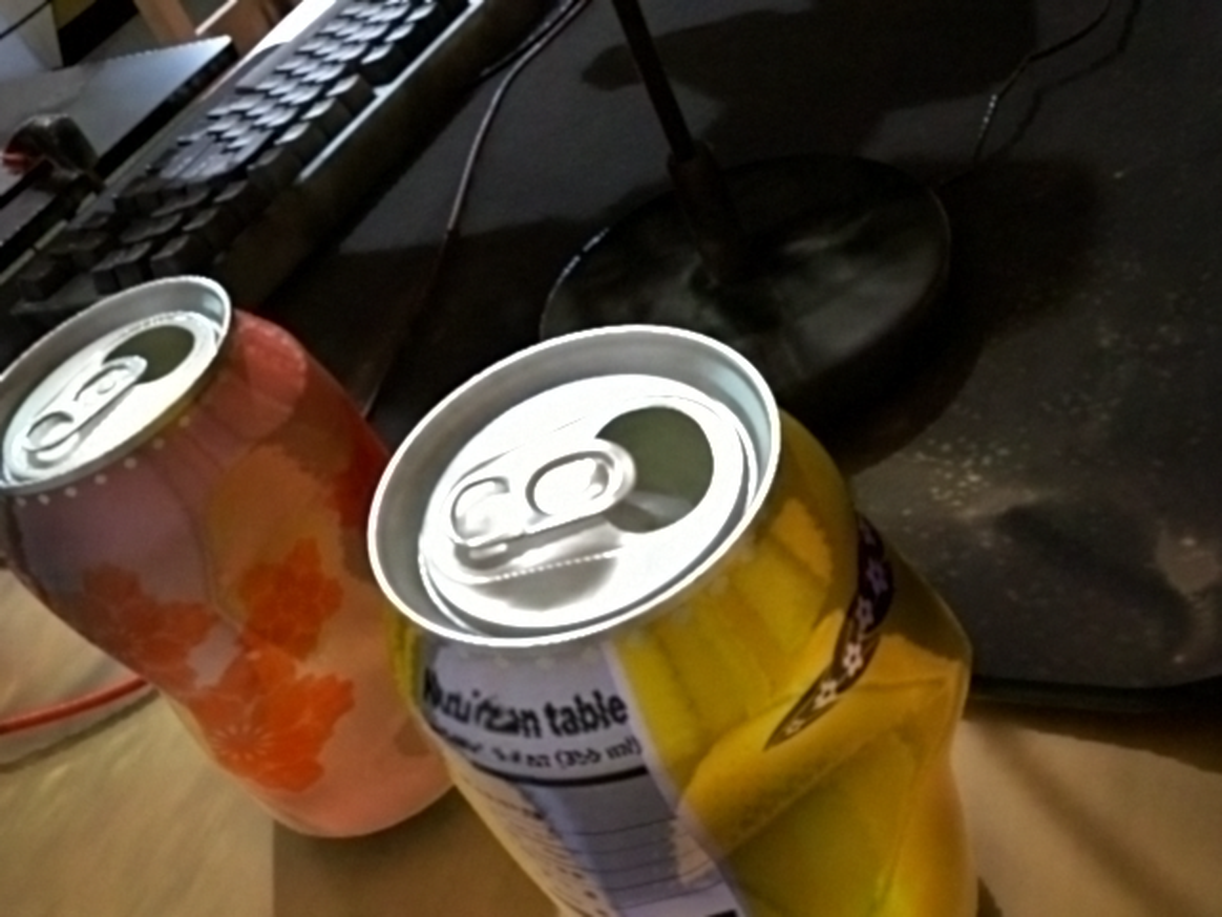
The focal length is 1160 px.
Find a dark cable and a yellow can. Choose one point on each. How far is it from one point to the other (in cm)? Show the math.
Dark cable: pixel (480, 81), depth: about 55.7 cm
Yellow can: pixel (745, 703), depth: about 13.2 cm
Gap in the image plane: about 22.3 cm
Depth gap = 55.7 - 13.2 = 42.5 cm
Straight-line distance = sqrt(gap in the image plane^2 + depth gap^2) = sqrt(22.3^2 + 42.5^2) = 48.0 cm
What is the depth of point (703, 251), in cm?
32.7
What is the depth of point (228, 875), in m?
0.273
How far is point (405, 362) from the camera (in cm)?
40.2
